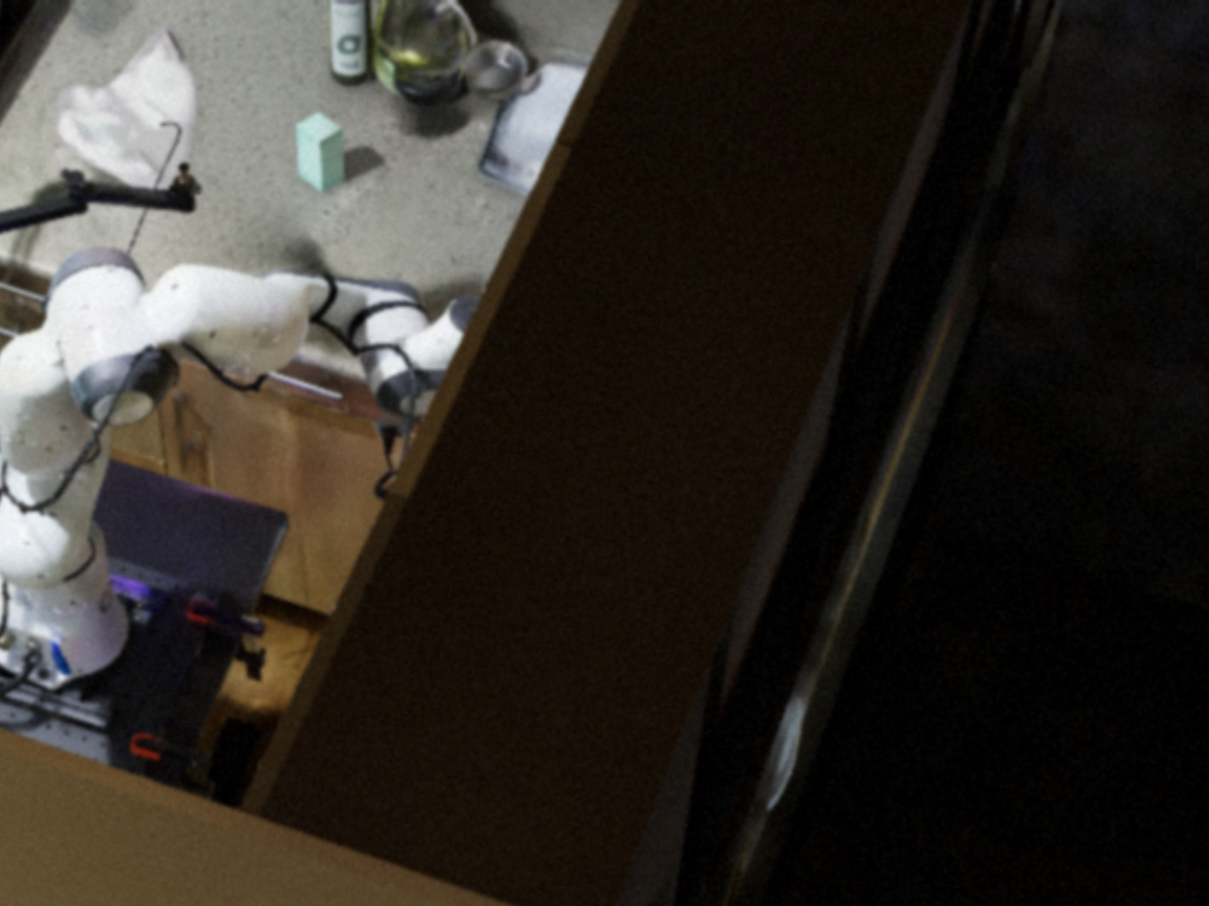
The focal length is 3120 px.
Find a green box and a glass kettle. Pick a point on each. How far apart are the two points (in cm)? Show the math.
Green box: at (327, 168), depth ~ 442.6 cm
Glass kettle: at (426, 67), depth ~ 450.2 cm
Difference across the image ~ 20.7 cm
Depth difference = 450.2 - 442.6 = 7.6 cm
Straight-line distance = sqrt(difference across the image**2 + depth difference**2) = sqrt(20.7**2 + 7.6**2) = 22.1 cm
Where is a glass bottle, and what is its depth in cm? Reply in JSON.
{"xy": [358, 62], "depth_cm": 452.4}
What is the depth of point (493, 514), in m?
2.565
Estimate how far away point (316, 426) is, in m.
4.509
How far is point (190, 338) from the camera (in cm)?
352.0
